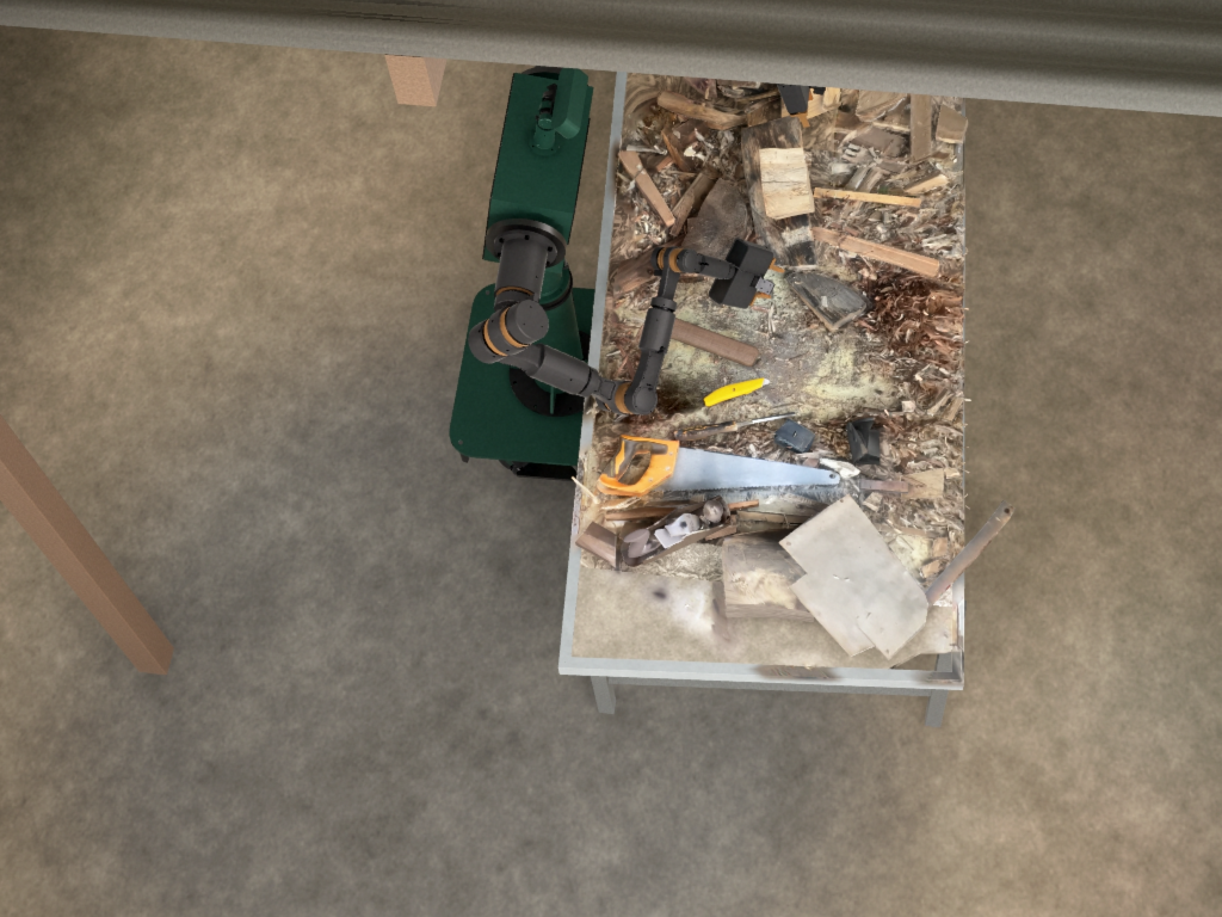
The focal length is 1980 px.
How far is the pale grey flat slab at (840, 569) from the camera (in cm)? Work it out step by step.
Actual span ~ 32.9 cm
Opposite edges: (804, 522), (901, 648)
Apparent span = sqrt((901 - 804)**2 + (648 - 522)**2) = 159 px
Distance from the camera = focal length * actual span / apparent span = 1980 * 32.9 / 159 = 409.7 cm
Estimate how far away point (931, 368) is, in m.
4.329
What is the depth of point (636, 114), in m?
4.692
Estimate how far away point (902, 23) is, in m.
2.406
